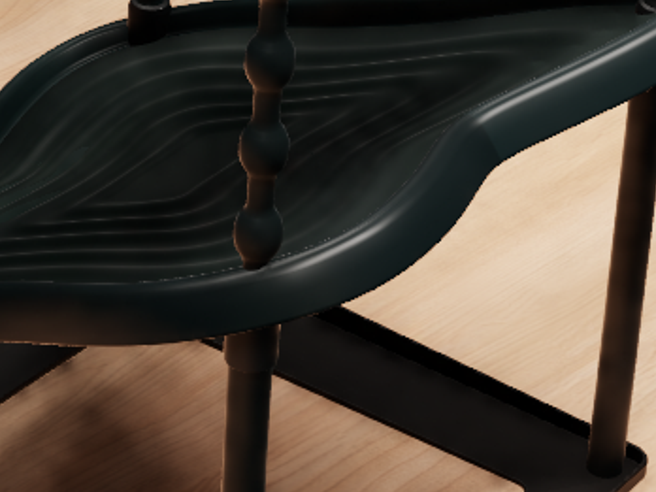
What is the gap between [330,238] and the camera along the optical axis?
1.197 meters

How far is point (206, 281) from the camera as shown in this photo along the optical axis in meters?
1.198

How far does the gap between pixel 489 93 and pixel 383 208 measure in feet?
0.453

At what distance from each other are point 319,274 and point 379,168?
0.106 m

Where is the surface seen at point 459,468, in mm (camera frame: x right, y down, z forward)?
(50, 85, 1484)

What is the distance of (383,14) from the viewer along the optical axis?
1.454 metres

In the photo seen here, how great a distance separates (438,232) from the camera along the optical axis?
1224 millimetres

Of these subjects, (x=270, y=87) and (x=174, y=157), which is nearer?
(x=270, y=87)

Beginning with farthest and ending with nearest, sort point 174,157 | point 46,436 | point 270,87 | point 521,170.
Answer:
point 521,170 > point 46,436 > point 174,157 > point 270,87

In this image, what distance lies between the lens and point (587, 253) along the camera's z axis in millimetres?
1616

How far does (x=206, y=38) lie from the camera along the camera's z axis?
151.0 cm

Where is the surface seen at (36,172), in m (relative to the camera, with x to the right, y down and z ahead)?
(-0.107, -0.027, 1.425)

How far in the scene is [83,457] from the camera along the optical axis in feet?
4.845

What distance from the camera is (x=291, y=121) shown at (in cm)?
137.9

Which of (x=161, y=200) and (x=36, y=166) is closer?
(x=161, y=200)

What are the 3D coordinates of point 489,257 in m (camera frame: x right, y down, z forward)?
(0.067, 0.005, 1.609)

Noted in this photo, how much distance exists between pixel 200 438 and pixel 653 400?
0.182 metres

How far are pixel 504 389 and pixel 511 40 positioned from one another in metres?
0.182

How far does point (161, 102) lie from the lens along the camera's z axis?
1.449 m

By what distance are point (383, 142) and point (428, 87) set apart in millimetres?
50

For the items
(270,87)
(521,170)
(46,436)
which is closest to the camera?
(270,87)

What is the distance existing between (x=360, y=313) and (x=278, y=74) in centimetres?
42.6

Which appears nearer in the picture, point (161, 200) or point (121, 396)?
point (161, 200)
